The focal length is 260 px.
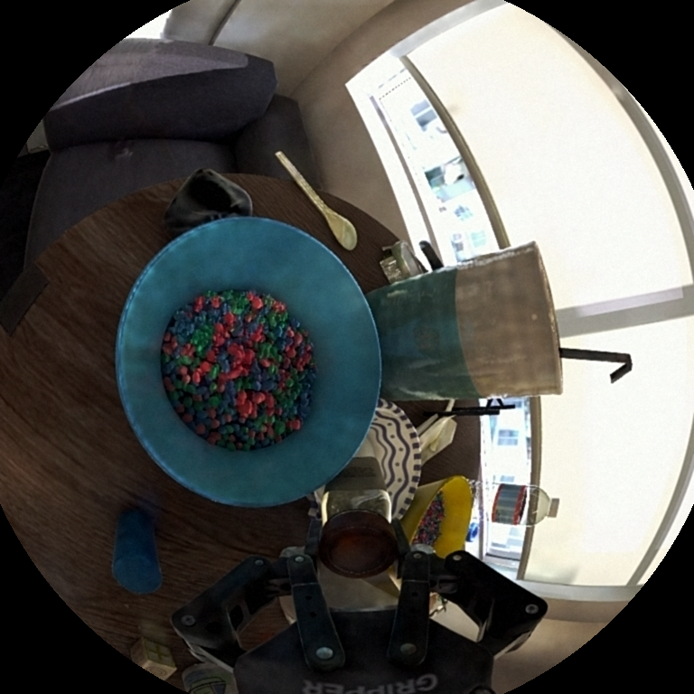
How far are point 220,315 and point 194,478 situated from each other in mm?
110

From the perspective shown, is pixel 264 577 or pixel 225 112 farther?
pixel 225 112

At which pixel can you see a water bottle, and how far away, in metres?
[490,507], 0.287 metres

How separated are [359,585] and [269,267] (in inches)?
11.00

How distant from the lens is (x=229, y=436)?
159 millimetres

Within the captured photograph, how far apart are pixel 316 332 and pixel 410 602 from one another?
7.69 inches

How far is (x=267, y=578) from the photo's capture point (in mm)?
82

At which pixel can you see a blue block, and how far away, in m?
[132,531], 0.091 m

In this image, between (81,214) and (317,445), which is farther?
(81,214)

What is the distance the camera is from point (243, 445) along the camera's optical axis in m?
0.165

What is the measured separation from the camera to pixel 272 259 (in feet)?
0.585

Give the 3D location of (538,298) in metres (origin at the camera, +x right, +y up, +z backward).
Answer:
(0.122, 0.031, -0.134)

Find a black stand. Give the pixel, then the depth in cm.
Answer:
(495, 411), 27.1 cm

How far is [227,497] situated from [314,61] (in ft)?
5.508

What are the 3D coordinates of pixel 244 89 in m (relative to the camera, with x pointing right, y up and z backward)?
(-0.388, 0.977, -0.592)

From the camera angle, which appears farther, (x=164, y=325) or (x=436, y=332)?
(x=436, y=332)

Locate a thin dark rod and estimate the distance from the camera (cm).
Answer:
(618, 374), 17.4 cm

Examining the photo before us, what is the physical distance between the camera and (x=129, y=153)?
1.782ft

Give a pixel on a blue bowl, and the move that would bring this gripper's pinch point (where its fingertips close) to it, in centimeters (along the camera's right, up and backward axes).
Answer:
(281, 316), offset (-5.9, 14.1, -6.9)

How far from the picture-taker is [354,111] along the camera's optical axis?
764 mm

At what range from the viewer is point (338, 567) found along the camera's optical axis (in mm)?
108

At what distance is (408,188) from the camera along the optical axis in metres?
0.858
